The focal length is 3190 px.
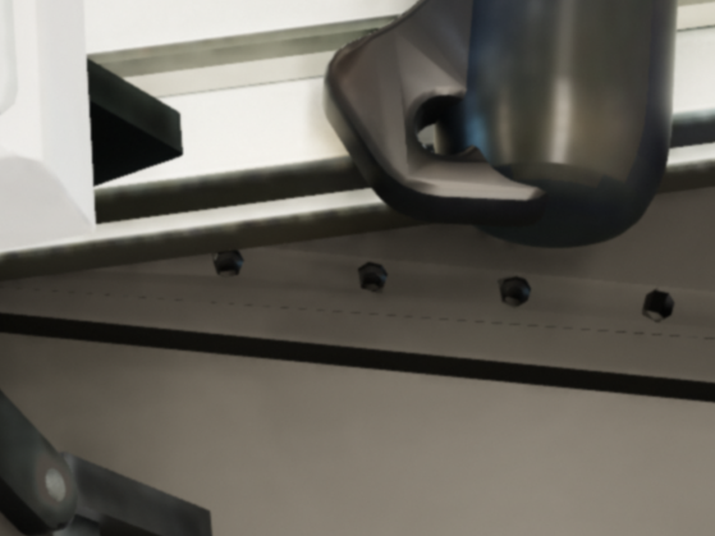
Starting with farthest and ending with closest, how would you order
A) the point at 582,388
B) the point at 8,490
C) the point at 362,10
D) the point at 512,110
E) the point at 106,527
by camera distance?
the point at 582,388, the point at 362,10, the point at 512,110, the point at 106,527, the point at 8,490

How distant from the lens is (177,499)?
0.45 m

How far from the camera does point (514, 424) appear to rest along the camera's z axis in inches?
22.25

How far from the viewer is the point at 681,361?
0.56 metres

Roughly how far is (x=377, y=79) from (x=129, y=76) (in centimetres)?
6.5

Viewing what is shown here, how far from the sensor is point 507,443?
56.4 centimetres

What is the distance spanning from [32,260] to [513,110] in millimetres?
104

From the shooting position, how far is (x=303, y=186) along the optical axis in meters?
0.53

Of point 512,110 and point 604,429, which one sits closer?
point 512,110

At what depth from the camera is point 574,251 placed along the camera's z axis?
1.845 ft

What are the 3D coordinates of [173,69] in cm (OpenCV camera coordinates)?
(-3.1, -3.4, 54.1)

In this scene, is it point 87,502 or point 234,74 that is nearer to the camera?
point 87,502

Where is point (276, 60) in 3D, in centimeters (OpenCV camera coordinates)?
(-1.4, -3.5, 54.2)

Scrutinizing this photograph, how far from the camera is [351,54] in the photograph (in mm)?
493

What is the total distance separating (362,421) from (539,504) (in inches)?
1.36

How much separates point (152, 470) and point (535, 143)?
0.372ft

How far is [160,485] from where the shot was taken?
56.0 cm
